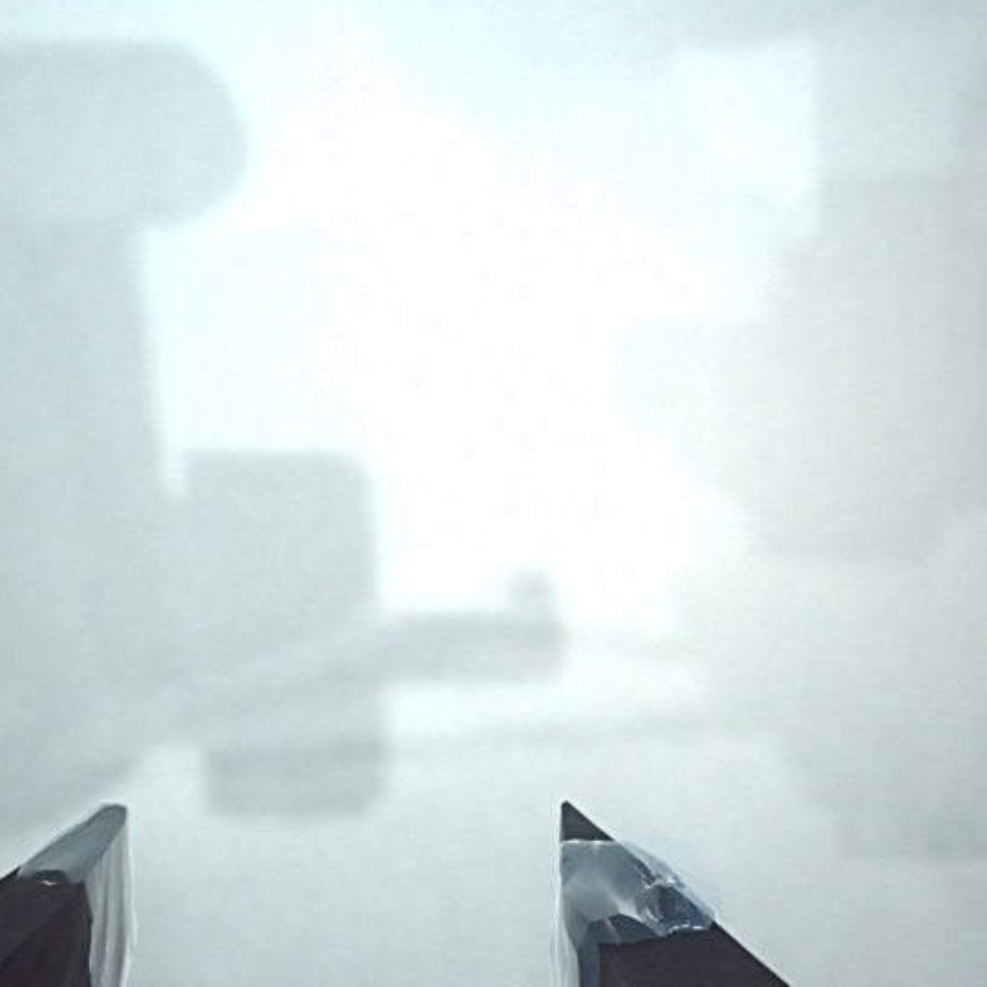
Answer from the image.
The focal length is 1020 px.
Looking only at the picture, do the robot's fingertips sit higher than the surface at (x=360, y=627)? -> No
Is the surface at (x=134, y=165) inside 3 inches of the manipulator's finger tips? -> No
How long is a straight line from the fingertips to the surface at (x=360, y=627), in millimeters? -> About 106 millimeters
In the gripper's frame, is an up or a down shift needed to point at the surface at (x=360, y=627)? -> Down
